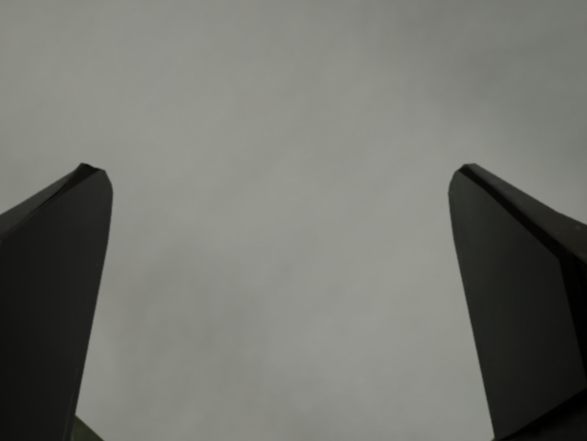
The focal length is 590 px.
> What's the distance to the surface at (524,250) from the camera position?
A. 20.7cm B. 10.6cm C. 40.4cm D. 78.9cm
B.
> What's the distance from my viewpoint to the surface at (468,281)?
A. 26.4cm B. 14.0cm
B.
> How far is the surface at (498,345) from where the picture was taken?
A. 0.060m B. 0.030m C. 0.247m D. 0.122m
D.
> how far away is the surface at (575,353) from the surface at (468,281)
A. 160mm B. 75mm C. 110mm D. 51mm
D.
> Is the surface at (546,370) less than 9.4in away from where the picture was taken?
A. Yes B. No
A.
